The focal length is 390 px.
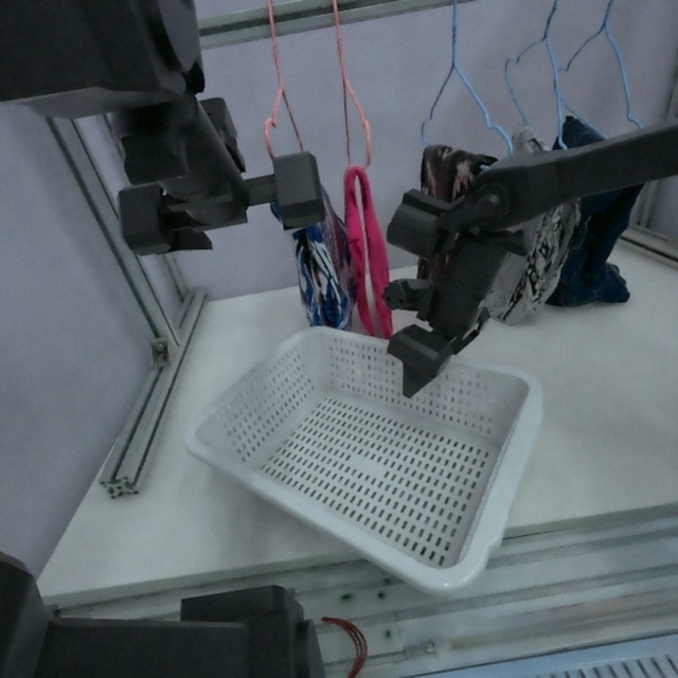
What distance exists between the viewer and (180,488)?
0.515 meters

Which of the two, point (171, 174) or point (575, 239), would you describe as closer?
point (171, 174)

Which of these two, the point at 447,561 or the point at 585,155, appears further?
the point at 447,561

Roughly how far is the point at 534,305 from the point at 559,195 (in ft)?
1.185

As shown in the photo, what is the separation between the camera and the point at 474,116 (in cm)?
84.7

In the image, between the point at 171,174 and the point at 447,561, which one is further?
the point at 447,561

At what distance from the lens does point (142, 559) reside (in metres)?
0.440

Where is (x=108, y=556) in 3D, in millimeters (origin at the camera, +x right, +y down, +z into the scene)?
(-268, 254, 450)

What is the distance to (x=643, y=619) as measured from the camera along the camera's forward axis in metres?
0.318

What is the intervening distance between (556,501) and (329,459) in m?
0.263

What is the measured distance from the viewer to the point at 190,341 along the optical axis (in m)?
0.817

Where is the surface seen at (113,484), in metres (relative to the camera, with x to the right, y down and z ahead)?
(-0.293, 0.190, 0.503)

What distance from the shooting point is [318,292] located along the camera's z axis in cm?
57.2

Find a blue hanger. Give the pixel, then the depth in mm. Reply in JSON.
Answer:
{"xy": [559, 112], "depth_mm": 530}

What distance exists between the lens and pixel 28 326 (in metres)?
0.515

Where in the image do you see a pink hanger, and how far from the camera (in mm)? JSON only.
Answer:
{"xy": [338, 39], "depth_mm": 497}

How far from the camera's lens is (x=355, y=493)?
1.492 feet

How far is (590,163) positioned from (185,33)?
302mm

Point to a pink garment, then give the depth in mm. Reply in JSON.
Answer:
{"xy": [376, 251], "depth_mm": 542}

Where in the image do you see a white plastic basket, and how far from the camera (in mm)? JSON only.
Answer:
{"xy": [500, 471], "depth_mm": 335}

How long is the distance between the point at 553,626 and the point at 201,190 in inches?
17.74
